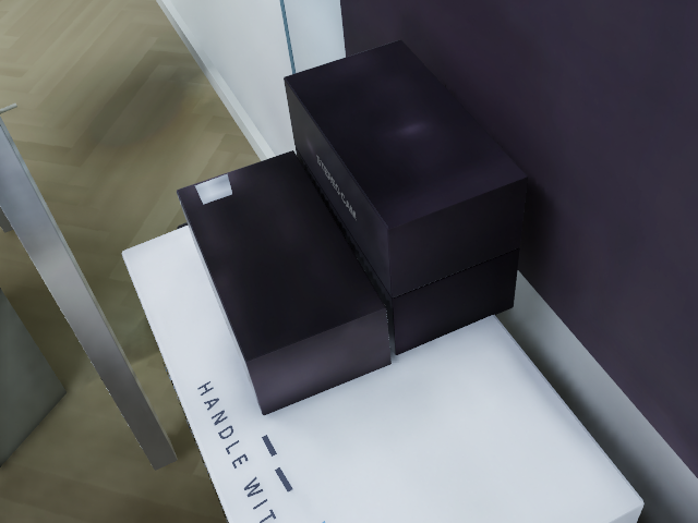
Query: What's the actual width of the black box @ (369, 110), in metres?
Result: 0.130
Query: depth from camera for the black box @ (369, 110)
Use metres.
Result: 0.625
